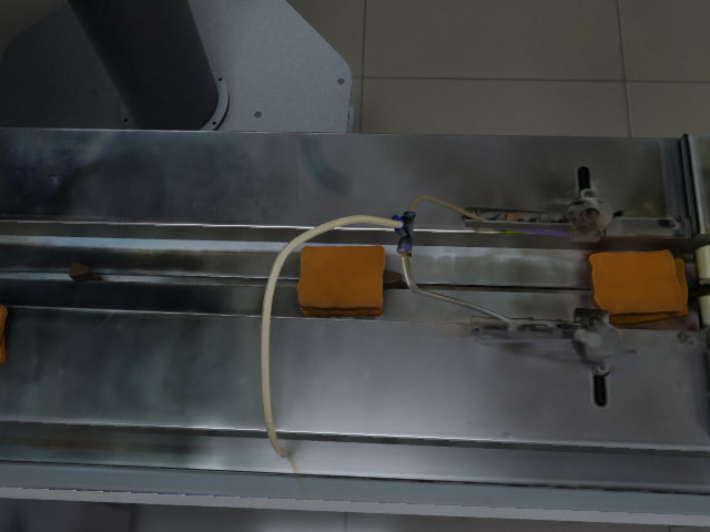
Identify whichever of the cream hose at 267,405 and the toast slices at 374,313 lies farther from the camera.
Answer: the toast slices
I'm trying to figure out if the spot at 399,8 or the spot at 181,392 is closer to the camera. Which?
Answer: the spot at 181,392
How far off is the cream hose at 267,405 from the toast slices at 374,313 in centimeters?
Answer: 21.2 cm
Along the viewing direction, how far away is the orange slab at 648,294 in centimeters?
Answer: 81.0 cm
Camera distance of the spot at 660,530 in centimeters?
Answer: 148.1 cm
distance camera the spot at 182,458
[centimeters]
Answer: 79.5 cm
